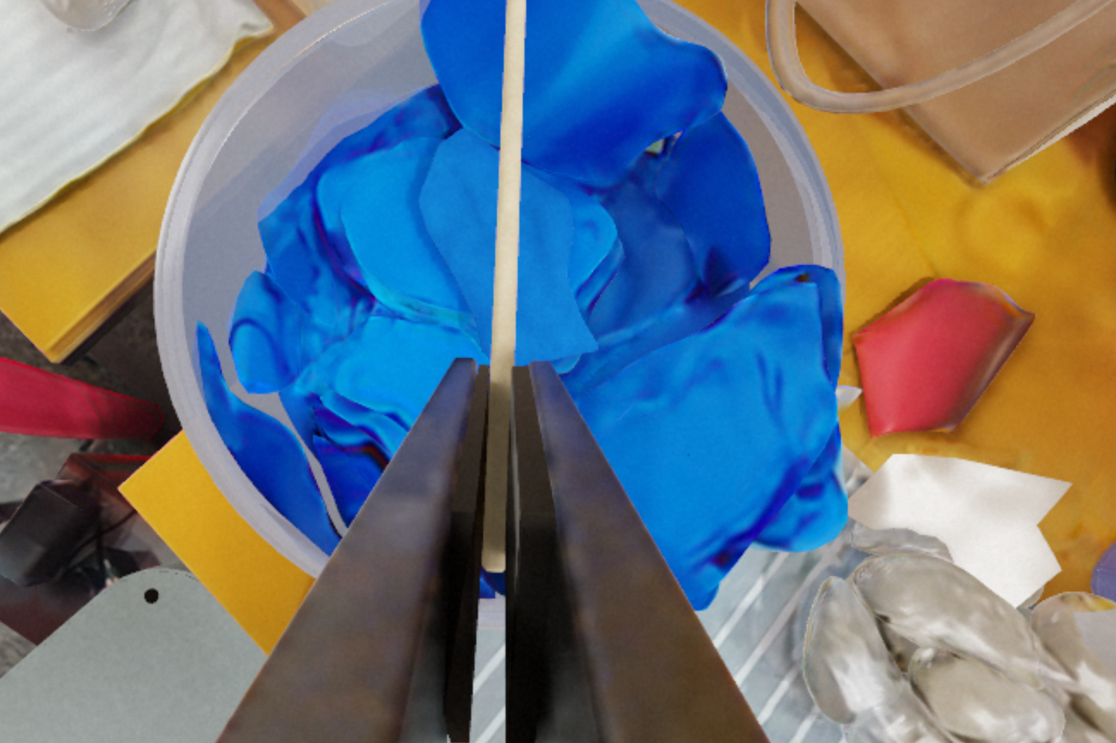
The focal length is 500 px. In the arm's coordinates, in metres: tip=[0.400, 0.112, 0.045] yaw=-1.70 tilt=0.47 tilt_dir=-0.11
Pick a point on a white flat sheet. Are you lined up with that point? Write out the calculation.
White flat sheet: at (1006, 537)
Going straight down, the gripper lands at: (498, 455)
Error right in the picture ≈ 0.243 m
Error up in the picture ≈ -0.027 m
Picture right, in the arm's axes = (cos(yaw), sin(yaw)) = (cos(-1.70), sin(-1.70)) = (-0.129, -0.992)
Picture up, in the arm's axes = (-sin(yaw), cos(yaw)) = (0.992, -0.129)
Move = error right × picture right + error up × picture up = 0.243 × (-0.129, -0.992) + (-0.027) × (0.992, -0.129) = (-0.058, -0.238) m
Goal = tip + move = (0.400, 0.112) + (-0.058, -0.238) = (0.342, -0.126) m
Distance to move = √((-0.058)² + (-0.238)²) = 0.245 m
Lined up (within 0.02 m)? 0.245 ≥ 0.02, so no
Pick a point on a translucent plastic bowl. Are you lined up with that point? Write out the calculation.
Translucent plastic bowl: at (220, 203)
Going straight down, the gripper lands at: (498, 455)
Error right in the picture ≈ -0.105 m
Error up in the picture ≈ 0.086 m
Picture right, in the arm's axes = (cos(yaw), sin(yaw)) = (cos(-1.70), sin(-1.70)) = (-0.129, -0.992)
Picture up, in the arm's axes = (-sin(yaw), cos(yaw)) = (0.992, -0.129)
Move = error right × picture right + error up × picture up = -0.105 × (-0.129, -0.992) + 0.086 × (0.992, -0.129) = (0.099, 0.093) m
Goal = tip + move = (0.400, 0.112) + (0.099, 0.093) = (0.499, 0.205) m
Distance to move = √(0.099² + 0.093²) = 0.136 m
Lined up (within 0.02 m)? 0.136 ≥ 0.02, so no
